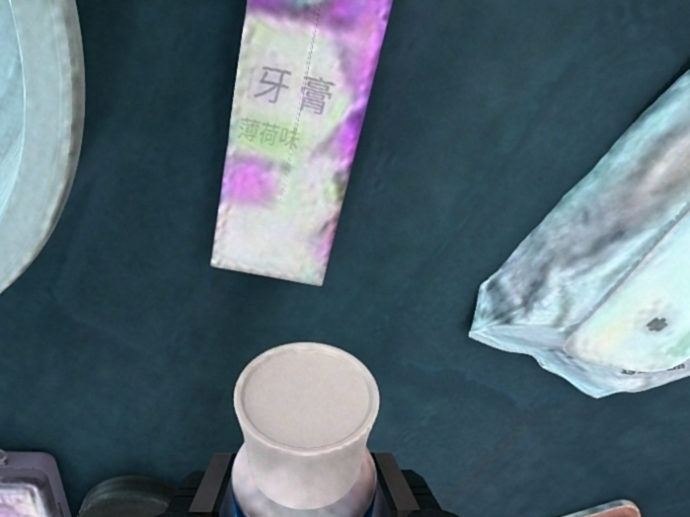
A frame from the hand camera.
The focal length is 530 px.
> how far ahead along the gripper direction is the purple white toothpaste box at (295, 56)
7.1 centimetres in the pointing direction.
